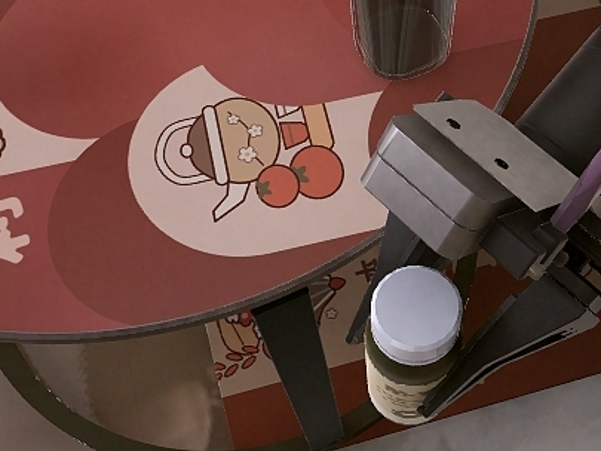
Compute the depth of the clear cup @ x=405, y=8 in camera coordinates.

about 45.8 centimeters

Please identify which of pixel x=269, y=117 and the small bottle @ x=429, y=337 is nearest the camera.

the small bottle @ x=429, y=337

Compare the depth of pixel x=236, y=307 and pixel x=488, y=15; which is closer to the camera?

pixel x=236, y=307

